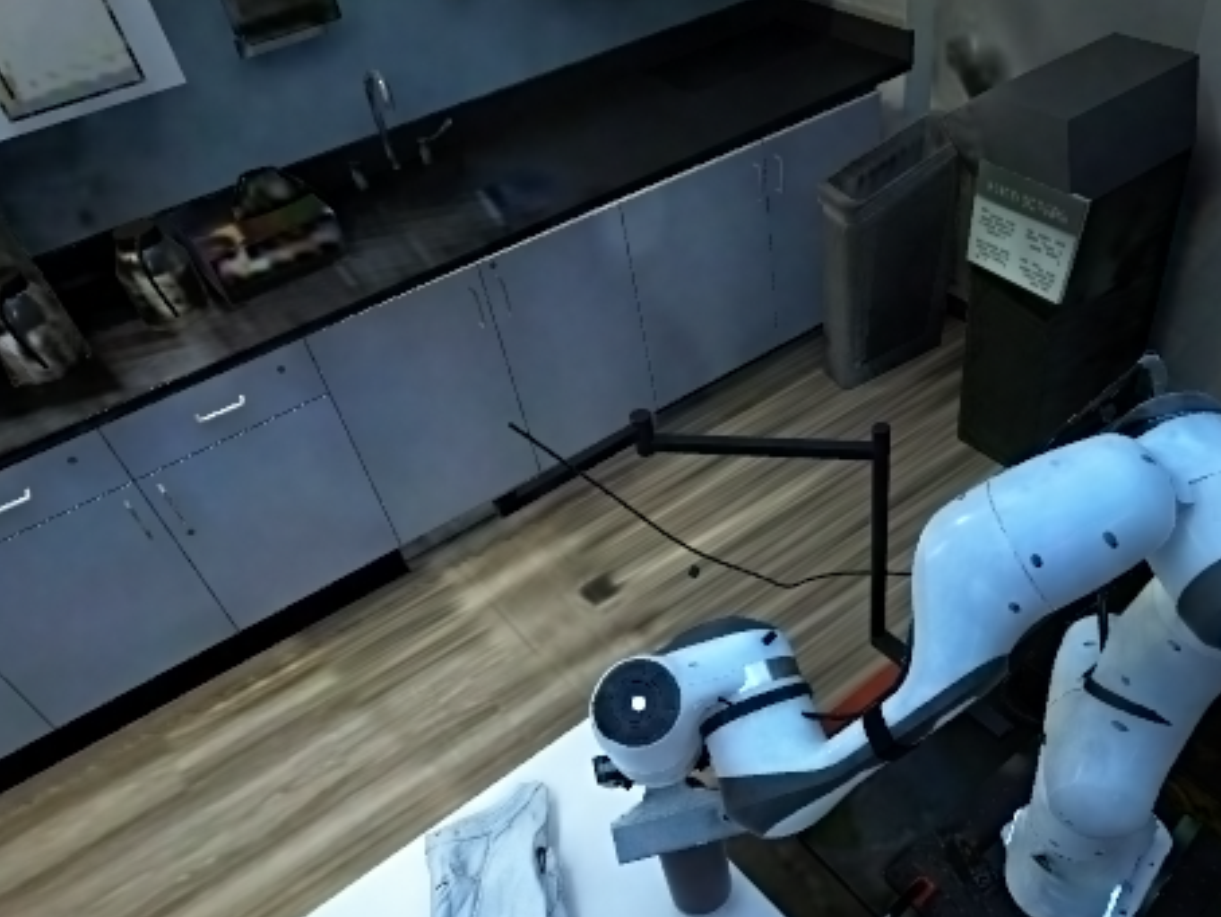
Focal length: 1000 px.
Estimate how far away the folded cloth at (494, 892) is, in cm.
128.1
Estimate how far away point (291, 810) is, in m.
2.364
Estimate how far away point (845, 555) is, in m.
2.796
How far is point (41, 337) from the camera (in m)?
2.125
